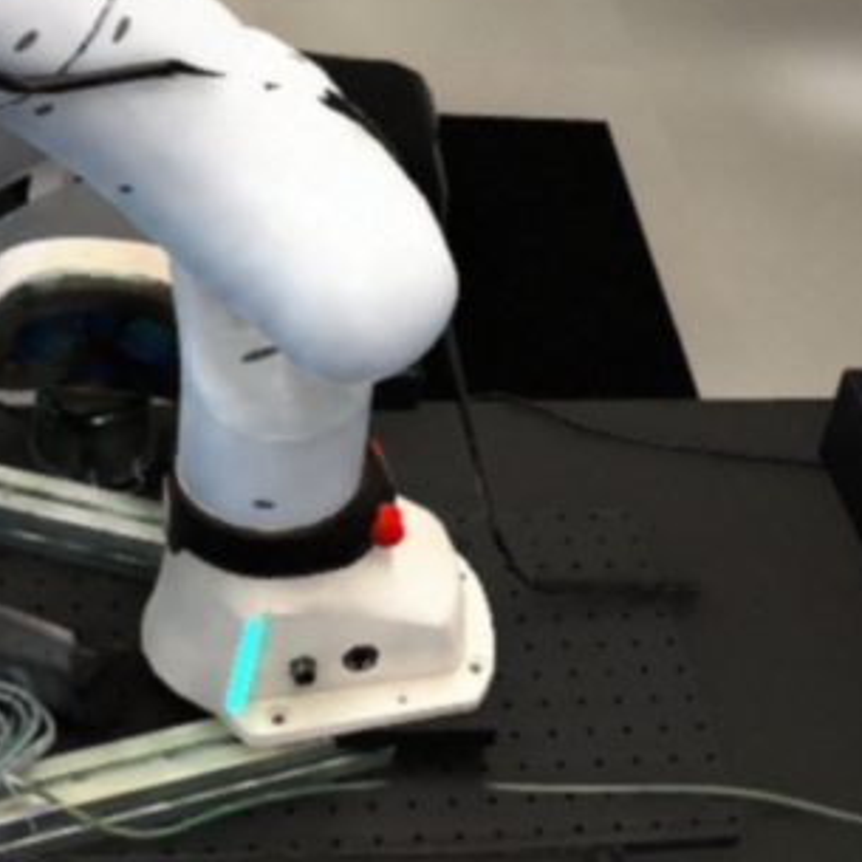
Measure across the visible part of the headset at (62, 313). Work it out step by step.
Physical size ≈ 11.1 cm
Edges: (57, 389), (68, 237)
Apparent size = √((68 - 57)² + (389 - 237)²) = 152 px
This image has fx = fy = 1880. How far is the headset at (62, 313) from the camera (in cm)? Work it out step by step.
Distance from the camera = focal length × physical size / apparent size = 1880 × 11.1 / 152 = 137.3 cm
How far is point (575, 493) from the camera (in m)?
1.436
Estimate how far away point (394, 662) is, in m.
1.157
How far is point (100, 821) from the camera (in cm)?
109.1
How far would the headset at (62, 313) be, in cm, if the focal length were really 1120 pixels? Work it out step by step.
Distance from the camera = focal length × physical size / apparent size = 1120 × 11.1 / 152 = 81.8 cm
